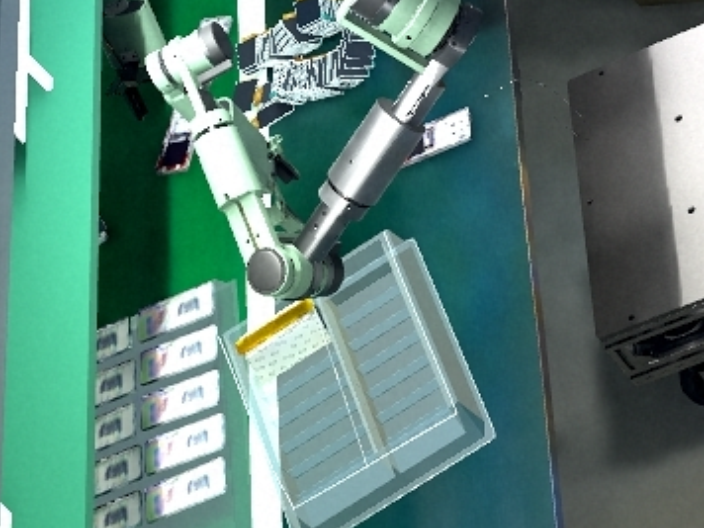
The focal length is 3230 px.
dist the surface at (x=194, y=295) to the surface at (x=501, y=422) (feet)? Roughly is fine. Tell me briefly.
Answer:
~2 ft
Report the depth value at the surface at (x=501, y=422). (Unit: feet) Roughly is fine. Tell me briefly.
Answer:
Close to 14 ft.
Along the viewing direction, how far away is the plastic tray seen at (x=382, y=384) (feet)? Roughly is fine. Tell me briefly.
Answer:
14 ft or so.
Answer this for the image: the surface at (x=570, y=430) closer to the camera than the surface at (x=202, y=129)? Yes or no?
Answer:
No
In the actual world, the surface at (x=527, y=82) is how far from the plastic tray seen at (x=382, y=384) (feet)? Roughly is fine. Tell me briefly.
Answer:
Best guess: 5 ft.
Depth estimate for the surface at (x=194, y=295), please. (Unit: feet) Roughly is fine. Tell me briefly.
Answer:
15 ft from the camera.
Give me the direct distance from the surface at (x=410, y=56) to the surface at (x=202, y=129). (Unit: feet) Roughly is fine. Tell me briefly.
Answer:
Looks like 1 ft.
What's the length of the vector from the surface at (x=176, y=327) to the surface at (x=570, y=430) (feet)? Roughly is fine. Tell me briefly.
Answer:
Somewhere around 3 ft.
